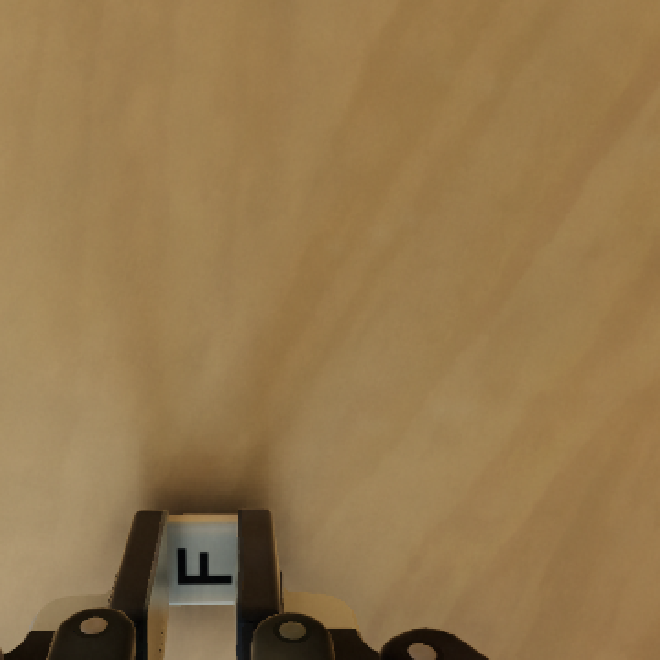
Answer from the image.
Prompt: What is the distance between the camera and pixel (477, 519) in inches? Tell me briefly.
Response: Depth: 6.8 inches.

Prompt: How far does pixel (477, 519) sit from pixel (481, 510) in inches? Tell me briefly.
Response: ~0.1 inches

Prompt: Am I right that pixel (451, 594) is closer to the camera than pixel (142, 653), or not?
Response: nope

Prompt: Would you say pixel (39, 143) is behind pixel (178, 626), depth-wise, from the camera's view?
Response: nope

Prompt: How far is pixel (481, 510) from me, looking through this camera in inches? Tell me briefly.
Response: Somewhere near 6.8 inches.

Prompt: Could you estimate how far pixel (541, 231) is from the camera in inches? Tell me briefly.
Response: Roughly 6.3 inches.

